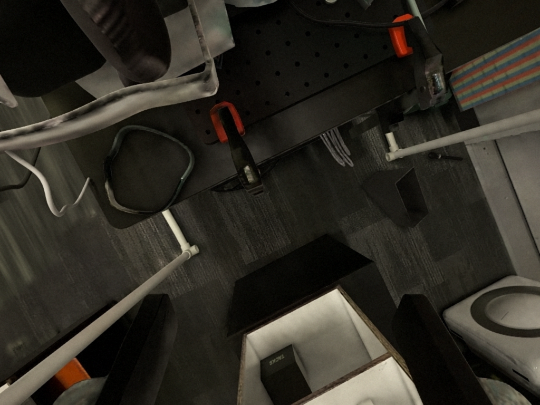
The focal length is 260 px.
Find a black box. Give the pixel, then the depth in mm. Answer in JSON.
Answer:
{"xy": [281, 356], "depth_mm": 699}

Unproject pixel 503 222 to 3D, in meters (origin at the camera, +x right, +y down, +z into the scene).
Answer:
(1.152, 0.098, 1.269)

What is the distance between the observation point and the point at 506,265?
1288mm

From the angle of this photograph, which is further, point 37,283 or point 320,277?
point 37,283

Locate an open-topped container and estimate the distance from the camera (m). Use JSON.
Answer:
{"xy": [400, 187], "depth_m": 1.126}

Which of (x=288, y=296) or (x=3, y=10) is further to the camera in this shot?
(x=288, y=296)

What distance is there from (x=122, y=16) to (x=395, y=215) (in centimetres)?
122.6

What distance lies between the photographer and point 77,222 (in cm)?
116.7

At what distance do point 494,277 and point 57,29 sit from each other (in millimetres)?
1759

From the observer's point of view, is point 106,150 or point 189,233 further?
point 189,233

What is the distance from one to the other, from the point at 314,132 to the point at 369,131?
1027 millimetres

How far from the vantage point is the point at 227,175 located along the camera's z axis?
0.31m

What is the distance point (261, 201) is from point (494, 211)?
1145 mm

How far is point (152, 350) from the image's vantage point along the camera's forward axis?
0.258ft

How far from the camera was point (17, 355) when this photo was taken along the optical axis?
1182mm

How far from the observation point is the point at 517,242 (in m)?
1.28

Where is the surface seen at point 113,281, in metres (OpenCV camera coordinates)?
(-0.726, 0.365, 1.188)

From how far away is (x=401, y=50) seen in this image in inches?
11.50

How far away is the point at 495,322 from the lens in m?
1.04
